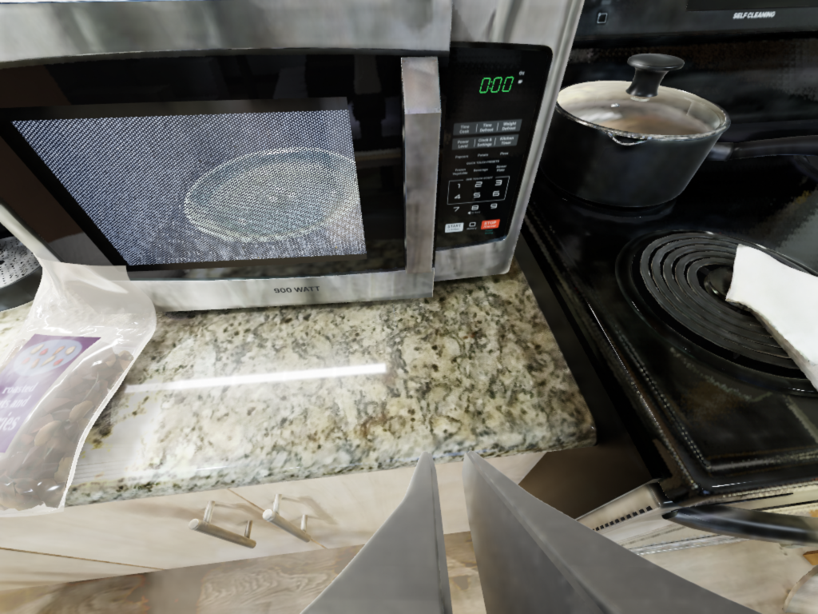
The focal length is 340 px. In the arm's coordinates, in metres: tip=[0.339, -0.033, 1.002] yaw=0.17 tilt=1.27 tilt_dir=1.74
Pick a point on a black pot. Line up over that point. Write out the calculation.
Black pot: pixel (626, 182)
Where the gripper would land: (417, 586)
Gap right in the image: about 0.252 m
Gap up in the image: about 0.349 m
Image right, in the arm's axes = (cos(yaw), sin(yaw)) = (cos(0.17), sin(0.17)) = (0.986, 0.169)
Image up, in the arm's axes = (-sin(yaw), cos(yaw)) = (-0.169, 0.986)
Move = gap right * image right + gap up * image up = 0.252 * (0.986, 0.169) + 0.349 * (-0.169, 0.986) = (0.189, 0.387) m
Target = tip + move = (0.339, -0.033) + (0.189, 0.387) = (0.528, 0.354) m
Length of the move = sqrt(0.189^2 + 0.387^2) = 0.431 m
Lined up before moving (within 0.02 m)? 0.431 >= 0.02, so no
